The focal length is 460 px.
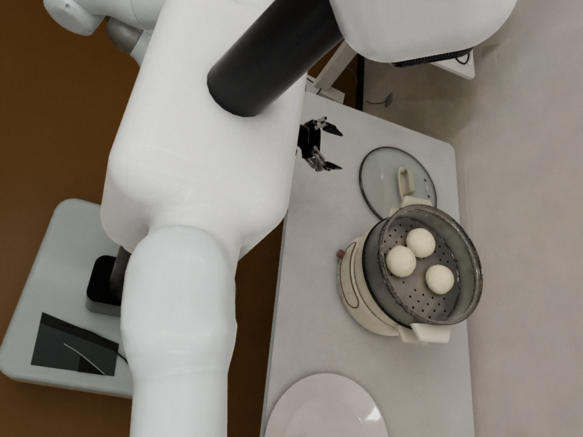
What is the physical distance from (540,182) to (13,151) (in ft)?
5.879

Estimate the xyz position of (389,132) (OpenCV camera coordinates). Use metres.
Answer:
(0.322, -0.283, 1.503)

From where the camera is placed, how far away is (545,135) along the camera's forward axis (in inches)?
50.50

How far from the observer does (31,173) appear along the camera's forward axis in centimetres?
171.3

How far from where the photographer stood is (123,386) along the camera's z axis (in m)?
1.360

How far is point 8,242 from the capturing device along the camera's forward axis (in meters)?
1.600

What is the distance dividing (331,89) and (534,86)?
1.252m

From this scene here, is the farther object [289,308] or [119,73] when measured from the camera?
[119,73]

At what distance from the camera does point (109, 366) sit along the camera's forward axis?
4.471 feet

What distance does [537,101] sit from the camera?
1.341 m

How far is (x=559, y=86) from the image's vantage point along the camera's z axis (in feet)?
4.207

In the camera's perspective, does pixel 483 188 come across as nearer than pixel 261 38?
No

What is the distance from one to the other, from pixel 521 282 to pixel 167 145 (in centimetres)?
110.1

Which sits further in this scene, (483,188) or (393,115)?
(393,115)

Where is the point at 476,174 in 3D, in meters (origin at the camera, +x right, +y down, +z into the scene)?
(0.607, -0.145, 1.505)

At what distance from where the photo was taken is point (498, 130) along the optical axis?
57.58 inches

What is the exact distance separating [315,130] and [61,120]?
124.9cm
